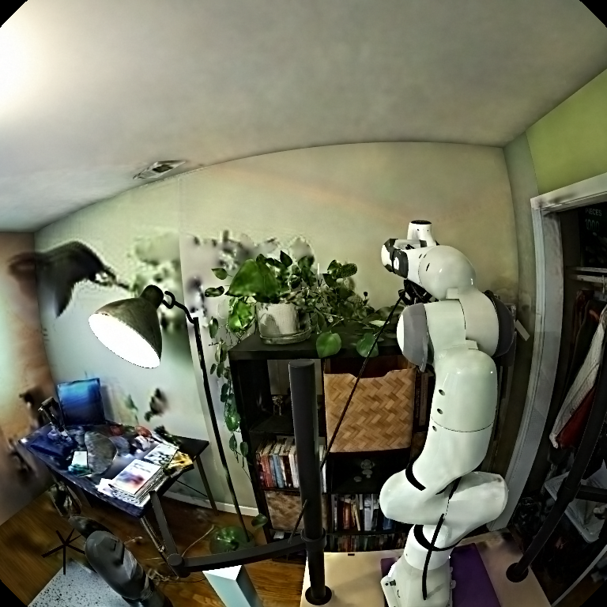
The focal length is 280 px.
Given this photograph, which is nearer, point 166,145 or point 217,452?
point 166,145

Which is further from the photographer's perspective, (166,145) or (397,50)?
(166,145)

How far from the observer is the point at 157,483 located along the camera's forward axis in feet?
3.736

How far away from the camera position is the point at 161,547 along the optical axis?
40.99 inches

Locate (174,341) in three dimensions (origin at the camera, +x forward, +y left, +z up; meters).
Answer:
(1.593, 0.789, -0.234)

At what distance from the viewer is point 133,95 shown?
2.087 ft

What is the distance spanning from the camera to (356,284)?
138.7 cm

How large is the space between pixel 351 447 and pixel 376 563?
44.7cm

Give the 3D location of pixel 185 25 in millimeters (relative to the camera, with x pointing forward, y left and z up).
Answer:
(410, 291, 685)

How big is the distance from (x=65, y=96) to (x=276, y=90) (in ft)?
2.392

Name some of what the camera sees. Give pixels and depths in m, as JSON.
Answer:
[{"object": "green trailing plant", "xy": [295, 302], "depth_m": 1.085}]

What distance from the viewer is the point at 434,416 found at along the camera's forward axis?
0.380 metres

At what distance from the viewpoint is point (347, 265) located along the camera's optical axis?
1.110 meters

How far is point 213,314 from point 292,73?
1242 millimetres

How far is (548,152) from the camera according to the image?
0.780 meters

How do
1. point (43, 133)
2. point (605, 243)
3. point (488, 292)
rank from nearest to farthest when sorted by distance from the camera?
1. point (488, 292)
2. point (43, 133)
3. point (605, 243)

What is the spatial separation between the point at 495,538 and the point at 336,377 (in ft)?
2.548

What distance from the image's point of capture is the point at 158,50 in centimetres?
47.1
